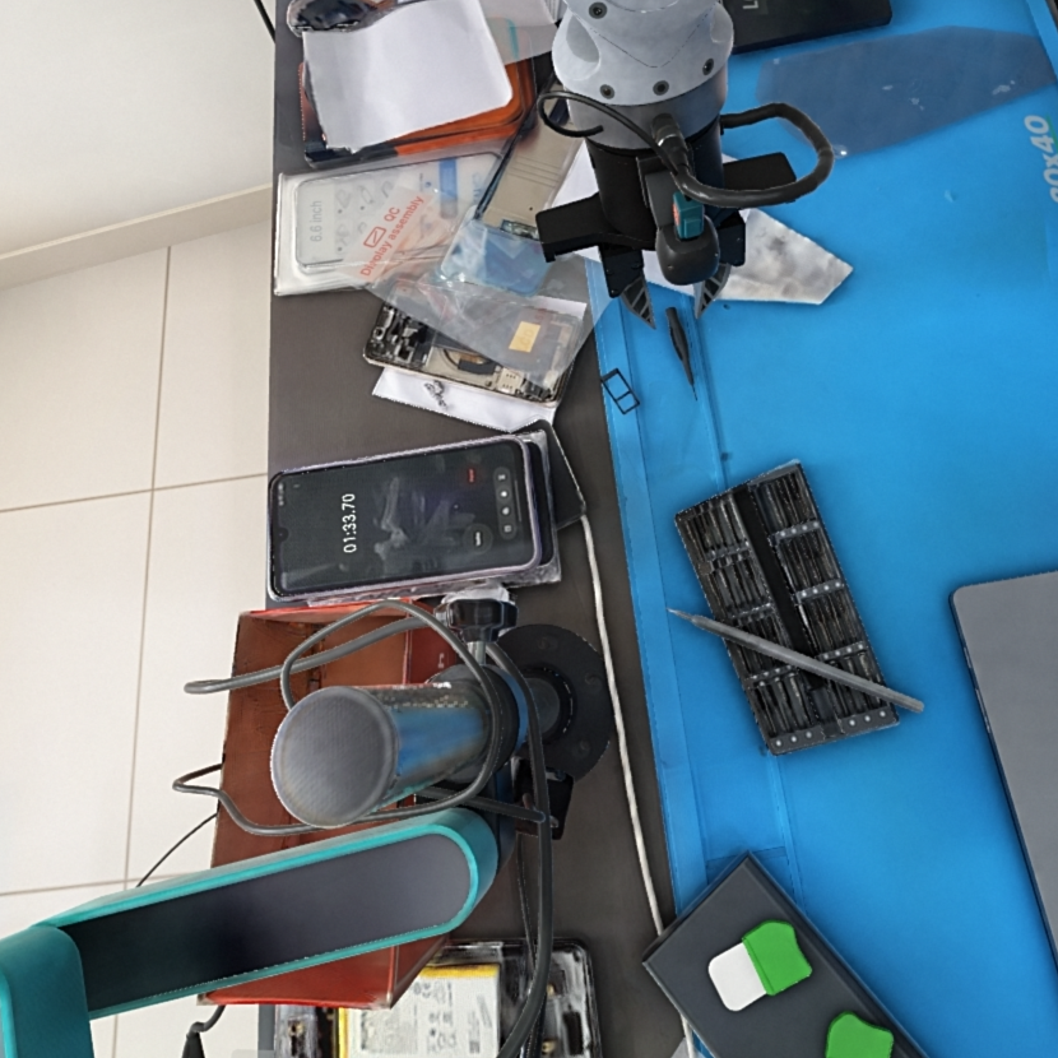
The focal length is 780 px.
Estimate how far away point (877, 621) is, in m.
0.466
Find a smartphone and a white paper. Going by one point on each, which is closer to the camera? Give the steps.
Smartphone: pixel (446, 507), depth ≈ 47.2 cm
White paper: pixel (358, 72), depth ≈ 57.5 cm
Comparison: 47.2 < 57.5
Closer: smartphone
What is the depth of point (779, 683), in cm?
44.5
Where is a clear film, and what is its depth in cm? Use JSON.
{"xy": [910, 77], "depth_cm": 57.0}
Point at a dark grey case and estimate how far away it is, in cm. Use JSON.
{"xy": [799, 1040], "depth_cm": 39.0}
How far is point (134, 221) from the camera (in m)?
1.453
